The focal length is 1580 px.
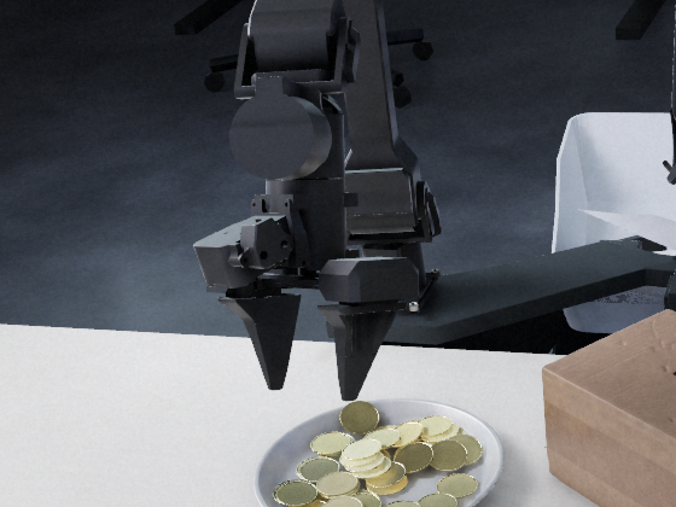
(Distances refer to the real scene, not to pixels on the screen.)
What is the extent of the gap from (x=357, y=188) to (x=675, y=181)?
1.239 ft

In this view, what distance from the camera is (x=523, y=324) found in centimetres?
160.8

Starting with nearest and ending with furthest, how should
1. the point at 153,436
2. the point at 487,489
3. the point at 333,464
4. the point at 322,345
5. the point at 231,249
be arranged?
the point at 231,249 → the point at 487,489 → the point at 333,464 → the point at 153,436 → the point at 322,345

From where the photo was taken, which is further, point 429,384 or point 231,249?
point 429,384

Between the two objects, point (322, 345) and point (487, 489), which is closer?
point (487, 489)

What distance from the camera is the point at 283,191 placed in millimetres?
1122

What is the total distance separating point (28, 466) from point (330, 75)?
48.7 cm

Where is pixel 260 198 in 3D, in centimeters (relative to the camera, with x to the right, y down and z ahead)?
(-5.6, -3.9, 114.2)

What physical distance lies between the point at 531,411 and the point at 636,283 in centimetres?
23.1

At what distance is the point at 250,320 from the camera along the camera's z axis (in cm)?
118.3

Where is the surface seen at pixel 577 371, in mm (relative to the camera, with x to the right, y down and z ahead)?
(182, 90, 1196)

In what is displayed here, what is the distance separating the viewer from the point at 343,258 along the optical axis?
44.71 inches

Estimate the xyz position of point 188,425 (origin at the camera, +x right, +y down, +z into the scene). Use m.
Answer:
(-0.131, 0.152, 1.405)

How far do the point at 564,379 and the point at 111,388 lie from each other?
0.482 m

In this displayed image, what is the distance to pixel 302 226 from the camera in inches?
43.74

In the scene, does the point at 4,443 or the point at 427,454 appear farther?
the point at 4,443

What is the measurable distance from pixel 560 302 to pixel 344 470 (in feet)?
1.018

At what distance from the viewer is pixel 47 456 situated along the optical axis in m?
1.389

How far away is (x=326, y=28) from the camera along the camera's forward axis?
110.9 cm

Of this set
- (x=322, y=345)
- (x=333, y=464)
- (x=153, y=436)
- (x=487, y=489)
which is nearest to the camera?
(x=487, y=489)

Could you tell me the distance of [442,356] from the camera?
1.454 m

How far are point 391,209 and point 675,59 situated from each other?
0.284 metres

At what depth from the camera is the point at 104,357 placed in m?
1.539
